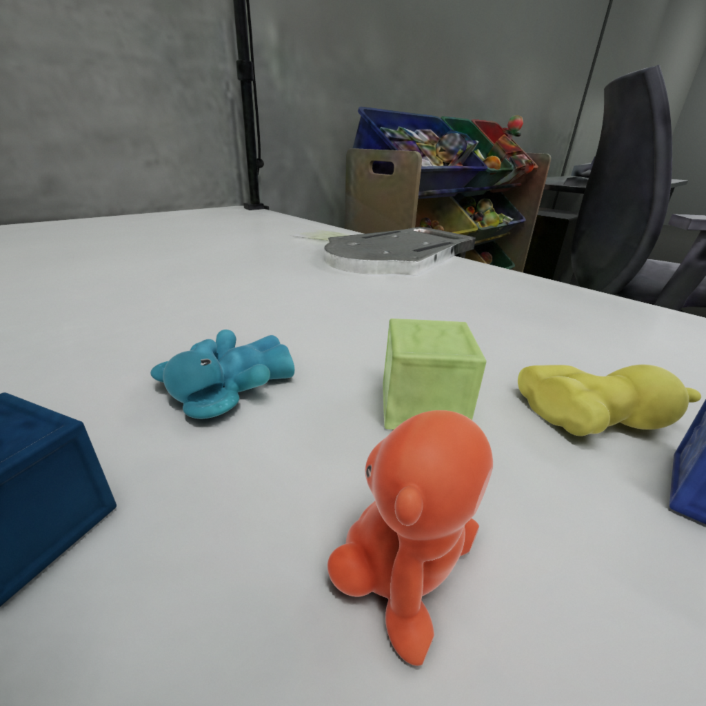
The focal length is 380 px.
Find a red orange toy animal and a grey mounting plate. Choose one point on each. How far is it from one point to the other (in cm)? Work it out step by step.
Red orange toy animal: at (417, 522), depth ~ 11.7 cm
Grey mounting plate: at (414, 248), depth ~ 59.4 cm
Gap in the image plane ~ 22.8 cm
Depth gap = 59.4 - 11.7 = 47.7 cm
Distance = sqrt(gap in the image plane**2 + depth gap**2) = sqrt(22.8**2 + 47.7**2) = 52.9 cm
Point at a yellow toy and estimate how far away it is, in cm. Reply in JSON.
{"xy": [613, 396], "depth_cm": 23.4}
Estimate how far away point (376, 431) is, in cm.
24.3
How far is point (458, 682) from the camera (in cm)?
13.0
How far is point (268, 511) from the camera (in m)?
0.188
